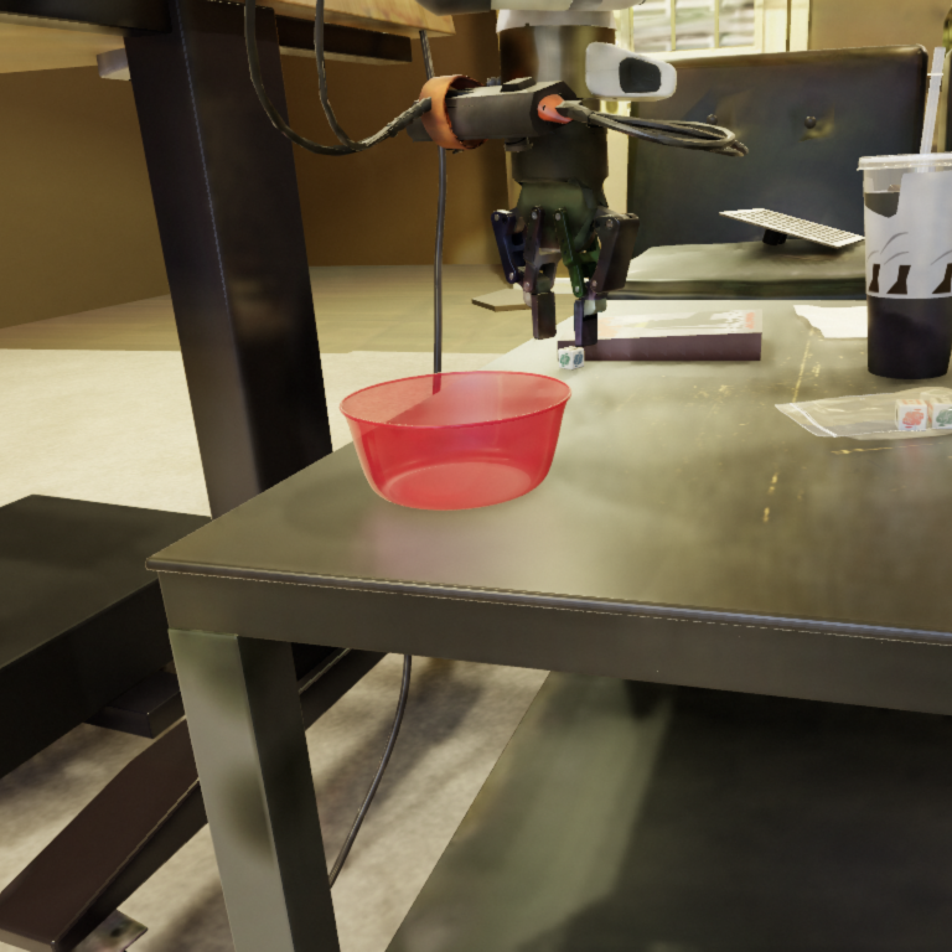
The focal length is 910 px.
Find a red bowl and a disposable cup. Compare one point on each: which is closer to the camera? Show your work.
Red bowl: pixel (438, 444), depth ≈ 41.8 cm
Disposable cup: pixel (912, 272), depth ≈ 63.7 cm
Depths: 41.8 < 63.7
Answer: red bowl
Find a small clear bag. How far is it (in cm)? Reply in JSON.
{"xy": [894, 415], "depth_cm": 52.6}
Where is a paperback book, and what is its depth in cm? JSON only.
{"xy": [619, 332], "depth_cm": 78.7}
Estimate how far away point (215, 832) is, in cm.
45.4
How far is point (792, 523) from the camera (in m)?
0.414
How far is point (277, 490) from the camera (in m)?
0.487
